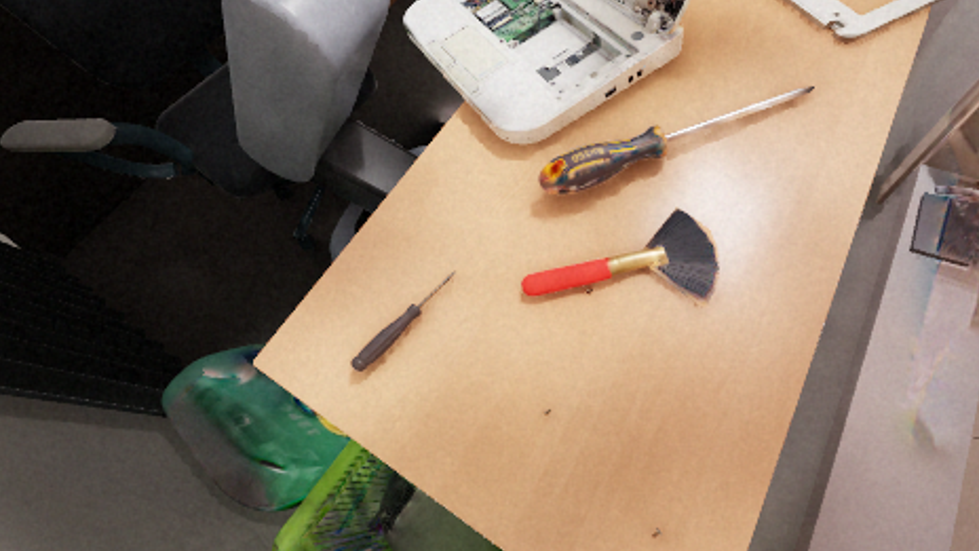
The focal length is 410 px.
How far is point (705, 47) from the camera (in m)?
0.417
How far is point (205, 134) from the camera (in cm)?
106.5
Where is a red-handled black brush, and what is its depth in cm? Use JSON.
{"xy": [680, 248], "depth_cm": 31.9}
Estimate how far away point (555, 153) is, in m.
0.386
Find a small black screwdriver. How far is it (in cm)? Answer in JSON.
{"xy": [370, 351], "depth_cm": 31.0}
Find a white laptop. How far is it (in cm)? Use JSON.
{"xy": [532, 32], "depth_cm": 45.5}
